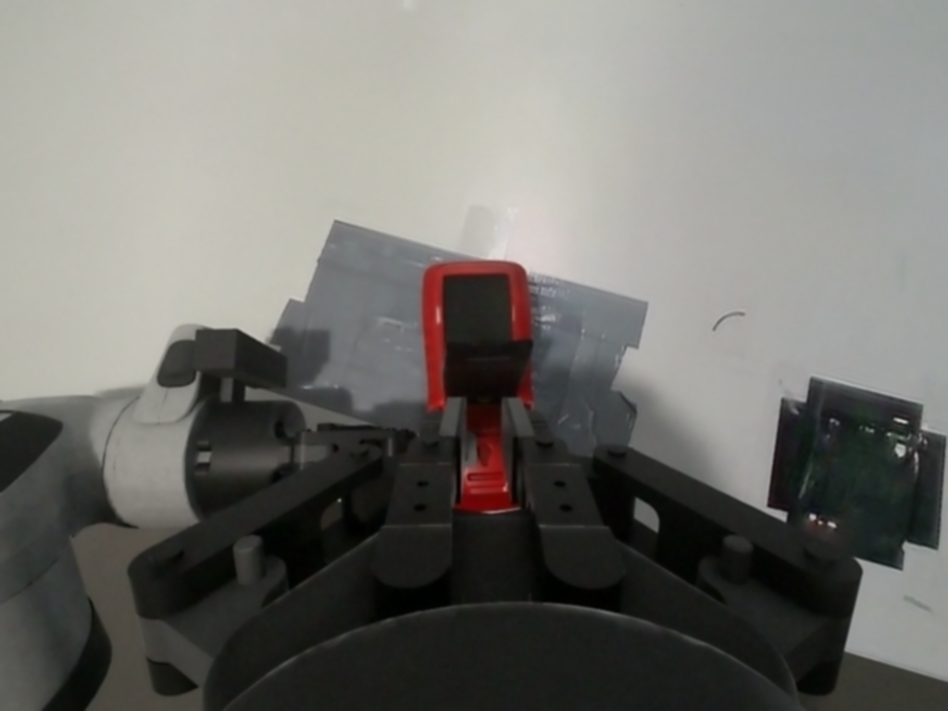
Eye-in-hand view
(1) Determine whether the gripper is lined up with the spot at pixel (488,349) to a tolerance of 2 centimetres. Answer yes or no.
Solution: Yes.
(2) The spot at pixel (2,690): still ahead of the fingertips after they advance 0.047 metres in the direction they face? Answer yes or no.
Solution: No.
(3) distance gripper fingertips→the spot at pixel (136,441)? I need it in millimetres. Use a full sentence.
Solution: Measured from the fingertips, the spot at pixel (136,441) is 234 millimetres away.
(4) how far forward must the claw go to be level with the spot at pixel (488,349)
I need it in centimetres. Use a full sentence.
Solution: Measured along the approach axis, the fingertips are short of the spot at pixel (488,349) by 8.6 centimetres.
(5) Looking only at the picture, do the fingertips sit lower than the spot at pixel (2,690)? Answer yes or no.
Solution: No.
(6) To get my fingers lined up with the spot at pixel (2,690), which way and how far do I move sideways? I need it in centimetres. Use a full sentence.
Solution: Laterally, the spot at pixel (2,690) lies away from the gripper tips by 22.8 centimetres left.
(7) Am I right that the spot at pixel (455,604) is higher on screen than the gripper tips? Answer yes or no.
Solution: No.
